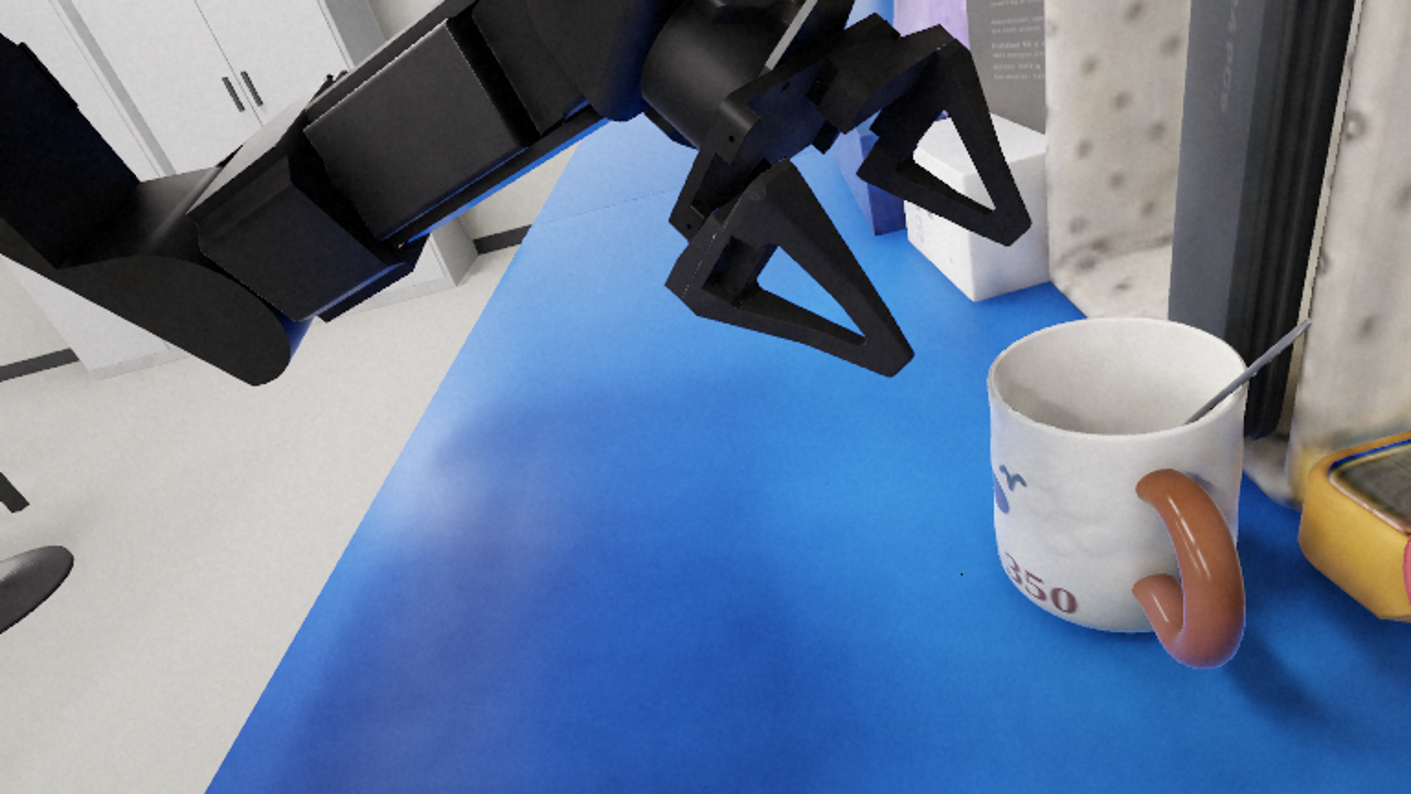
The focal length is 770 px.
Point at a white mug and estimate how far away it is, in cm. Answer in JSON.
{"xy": [1077, 454], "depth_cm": 24.9}
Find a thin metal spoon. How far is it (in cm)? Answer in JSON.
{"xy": [1286, 339], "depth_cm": 22.5}
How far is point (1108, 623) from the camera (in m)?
0.280
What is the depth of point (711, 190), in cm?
28.8
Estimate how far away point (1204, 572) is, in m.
0.214
